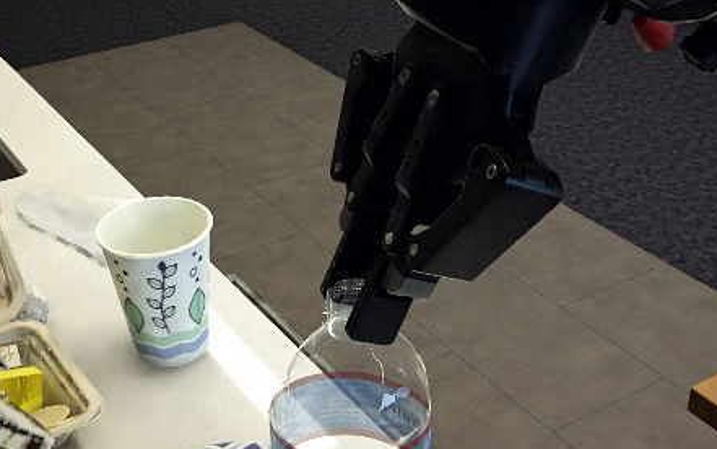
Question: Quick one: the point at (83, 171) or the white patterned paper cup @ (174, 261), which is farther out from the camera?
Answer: the point at (83, 171)

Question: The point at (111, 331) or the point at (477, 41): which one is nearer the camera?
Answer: the point at (477, 41)

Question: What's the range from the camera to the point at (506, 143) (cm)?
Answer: 37.1 cm

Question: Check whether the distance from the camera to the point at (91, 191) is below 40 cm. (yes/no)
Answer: no

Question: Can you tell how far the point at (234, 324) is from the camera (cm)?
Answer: 86.8 cm

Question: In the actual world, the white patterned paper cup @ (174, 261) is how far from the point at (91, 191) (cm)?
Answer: 35.2 cm

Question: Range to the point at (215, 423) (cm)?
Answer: 76.0 cm

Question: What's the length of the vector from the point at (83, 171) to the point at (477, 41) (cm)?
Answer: 82.0 cm

